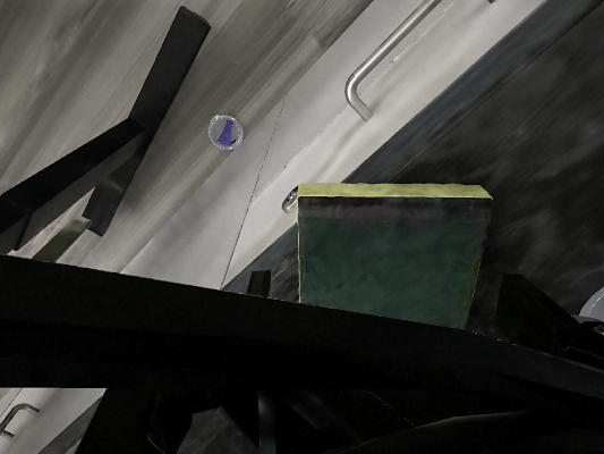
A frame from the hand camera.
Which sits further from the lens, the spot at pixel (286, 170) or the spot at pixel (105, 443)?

spot at pixel (286, 170)

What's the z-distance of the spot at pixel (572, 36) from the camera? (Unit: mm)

149

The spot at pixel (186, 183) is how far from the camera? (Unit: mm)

1133

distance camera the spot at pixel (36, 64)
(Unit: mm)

998

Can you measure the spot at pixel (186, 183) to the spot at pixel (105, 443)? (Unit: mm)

1105

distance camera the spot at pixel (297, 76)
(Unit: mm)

991

